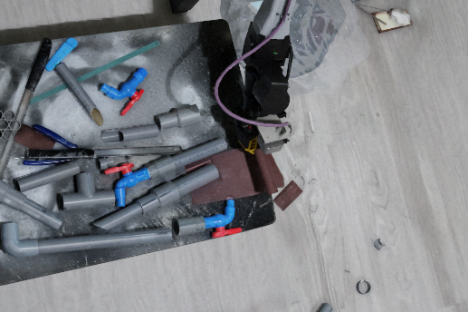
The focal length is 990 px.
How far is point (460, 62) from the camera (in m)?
2.752
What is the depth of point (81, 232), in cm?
193.1
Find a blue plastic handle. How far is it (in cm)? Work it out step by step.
Pixel: (54, 62)
Edges: (45, 68), (75, 39)
Size in pixels = √((75 − 45)² + (68 − 39)²) = 42 px
Actual size ≈ 8.8 cm
Depth = focal length × actual size / size in pixels = 990 × 8.8 / 42 = 207.4 cm
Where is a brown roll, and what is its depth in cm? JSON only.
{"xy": [272, 185], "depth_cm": 203.9}
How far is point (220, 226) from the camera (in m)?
2.023
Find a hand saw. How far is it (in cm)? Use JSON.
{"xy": [86, 154], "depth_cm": 196.2}
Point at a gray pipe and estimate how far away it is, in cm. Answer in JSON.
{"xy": [48, 219], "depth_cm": 188.3}
